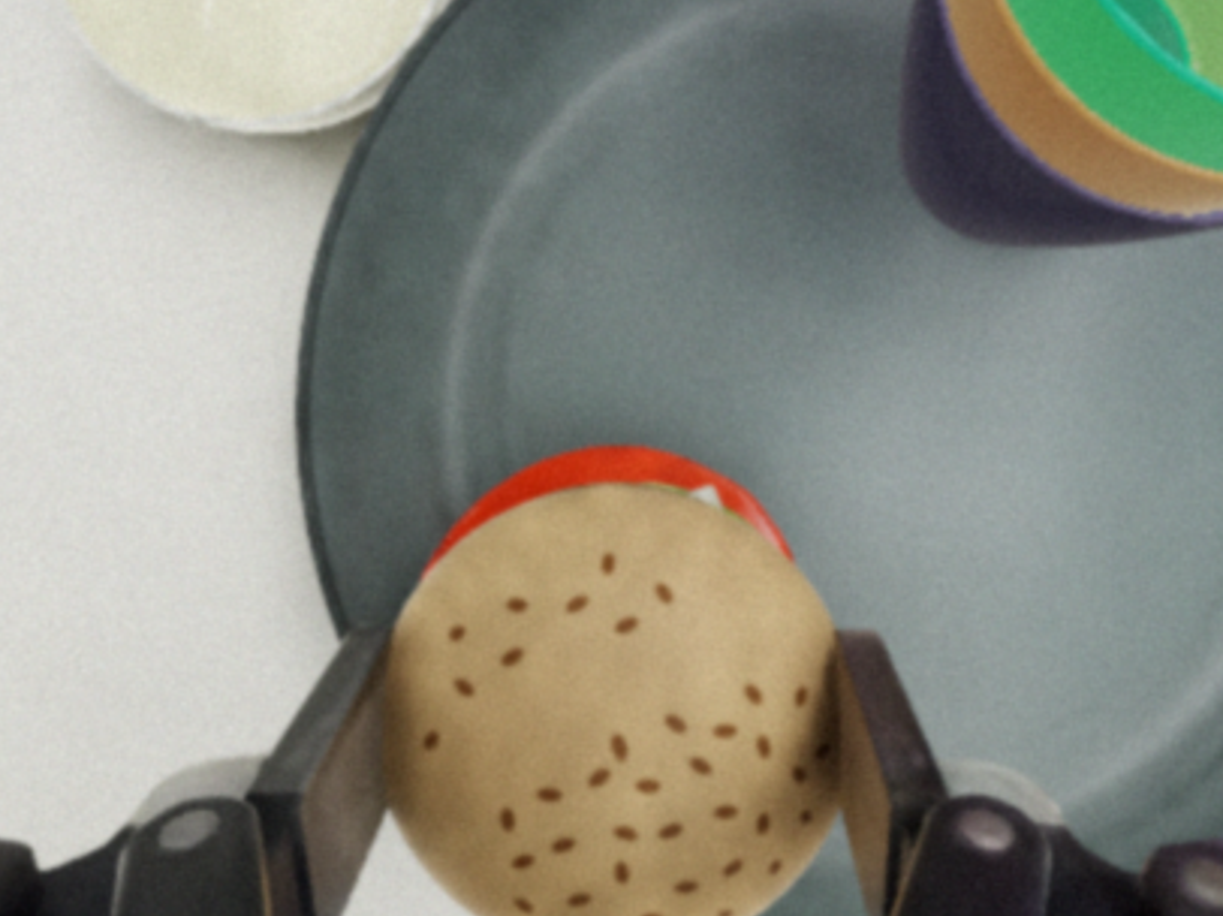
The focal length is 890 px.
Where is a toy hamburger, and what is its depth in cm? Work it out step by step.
Location: (634, 784)
Edge pixels: (382, 703), (839, 703)
Apparent size = 839 - 382 = 457 px
Real size ≈ 6.1 cm
Depth = focal length × real size / apparent size = 890 × 6.1 / 457 = 11.9 cm
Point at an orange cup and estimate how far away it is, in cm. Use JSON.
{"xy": [1043, 131], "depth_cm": 12.4}
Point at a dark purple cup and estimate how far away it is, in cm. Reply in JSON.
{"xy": [950, 164], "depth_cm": 15.8}
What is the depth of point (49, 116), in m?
0.22
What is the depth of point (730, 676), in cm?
11.4
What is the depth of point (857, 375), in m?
0.21
